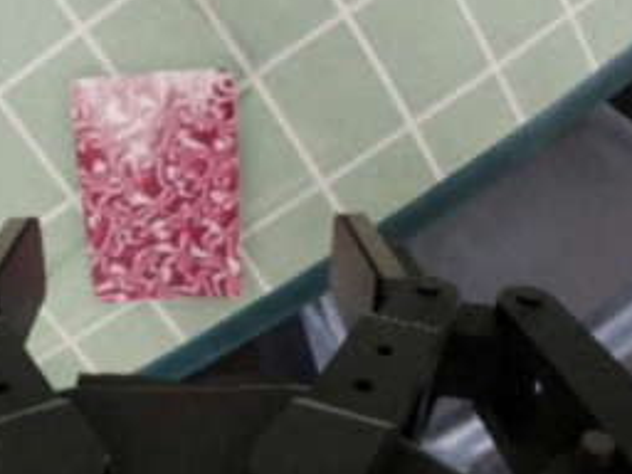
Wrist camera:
Taking depth into account, the surface at <413, 70> and the surface at <38, 53> are 131 mm apart.
The camera sees the surface at <95, 8> at a depth of 191 mm.
Straight-line distance, the pink patterned rectangle at <186, 208> to the surface at <583, 65>: 163 mm.
From the surface at <415, 198> to the surface at <60, 87> it is 136 mm.
The camera depth at the pink patterned rectangle at <186, 208> is 223 mm.
Along the camera's viewing axis, the surface at <583, 65> is 233 mm out.
Measured in 3D, the distance from the surface at <611, 297> to the surface at <95, 8> is 321 mm.
The camera is separated from the surface at <38, 53> by 193 mm.
